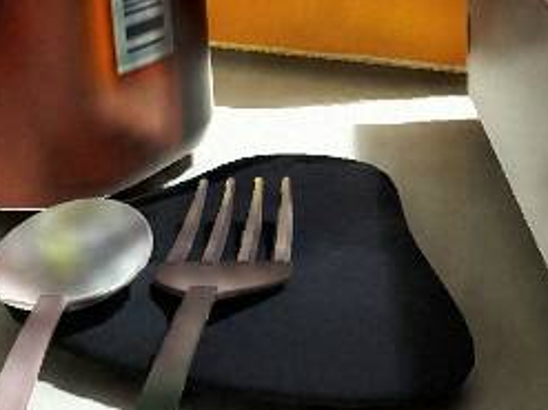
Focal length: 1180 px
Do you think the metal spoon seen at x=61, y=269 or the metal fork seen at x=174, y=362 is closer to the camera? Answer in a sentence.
When the metal spoon seen at x=61, y=269 and the metal fork seen at x=174, y=362 are compared by distance to the camera, the closer is the metal fork.

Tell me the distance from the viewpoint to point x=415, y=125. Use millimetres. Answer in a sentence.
The z-distance from the camera to point x=415, y=125 is 347 millimetres.

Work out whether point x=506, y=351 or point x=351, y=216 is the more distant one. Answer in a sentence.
As for point x=506, y=351 and point x=351, y=216, the farther away is point x=351, y=216.

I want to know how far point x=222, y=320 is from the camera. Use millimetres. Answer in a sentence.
From the viewpoint of this photo, point x=222, y=320 is 207 millimetres away.

